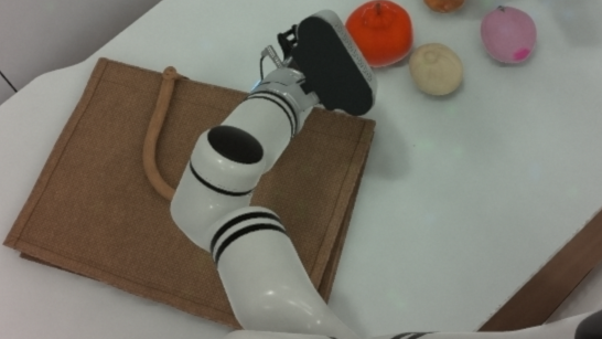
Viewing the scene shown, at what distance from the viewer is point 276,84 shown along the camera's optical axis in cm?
79.9

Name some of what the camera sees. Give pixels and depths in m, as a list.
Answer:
- pink fruit [501, 30]: 1.006 m

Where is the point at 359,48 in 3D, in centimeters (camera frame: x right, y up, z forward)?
(6.9, 14.3, 101.5)

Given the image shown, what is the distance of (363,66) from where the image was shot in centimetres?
77.3

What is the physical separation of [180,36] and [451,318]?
19.19 inches

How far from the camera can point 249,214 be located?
62.7 centimetres

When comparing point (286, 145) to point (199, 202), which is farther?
point (286, 145)

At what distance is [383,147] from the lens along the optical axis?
1.02 meters

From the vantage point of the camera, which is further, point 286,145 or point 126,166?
point 126,166

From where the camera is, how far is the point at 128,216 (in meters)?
0.98

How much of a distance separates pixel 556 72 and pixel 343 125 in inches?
10.62

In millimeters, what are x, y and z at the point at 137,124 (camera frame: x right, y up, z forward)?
(-192, 53, 1021)

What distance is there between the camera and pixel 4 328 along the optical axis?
975 millimetres

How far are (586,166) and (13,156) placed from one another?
26.83 inches

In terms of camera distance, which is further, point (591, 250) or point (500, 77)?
point (591, 250)

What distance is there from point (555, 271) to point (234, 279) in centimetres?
122.8

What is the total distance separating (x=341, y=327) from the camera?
1.888 feet

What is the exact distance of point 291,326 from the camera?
0.58m
